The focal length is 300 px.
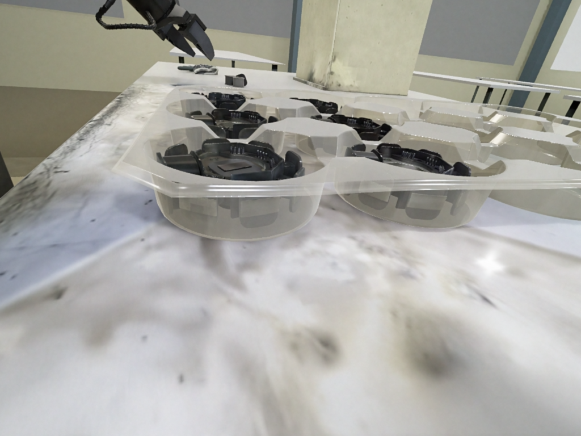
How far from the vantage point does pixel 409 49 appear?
2.710ft

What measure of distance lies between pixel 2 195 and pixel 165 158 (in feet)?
0.56

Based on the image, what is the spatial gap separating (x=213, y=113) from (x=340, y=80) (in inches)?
24.57

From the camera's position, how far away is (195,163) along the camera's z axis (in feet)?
0.51

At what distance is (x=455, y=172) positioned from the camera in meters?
0.21

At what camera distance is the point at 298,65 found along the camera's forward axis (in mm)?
1002

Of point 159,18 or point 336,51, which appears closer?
point 159,18

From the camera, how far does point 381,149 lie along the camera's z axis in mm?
224

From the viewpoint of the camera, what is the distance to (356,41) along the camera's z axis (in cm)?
77.3

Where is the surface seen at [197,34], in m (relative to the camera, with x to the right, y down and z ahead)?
(-0.177, -0.351, 0.564)

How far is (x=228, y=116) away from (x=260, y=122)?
5.1 centimetres

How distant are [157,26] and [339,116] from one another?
0.46m

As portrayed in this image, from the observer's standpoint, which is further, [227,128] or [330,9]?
[330,9]

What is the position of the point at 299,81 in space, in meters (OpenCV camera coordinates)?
(0.031, -0.449, 0.972)

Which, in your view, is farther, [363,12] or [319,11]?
[319,11]

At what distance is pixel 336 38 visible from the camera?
0.76 metres

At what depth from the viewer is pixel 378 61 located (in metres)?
0.82
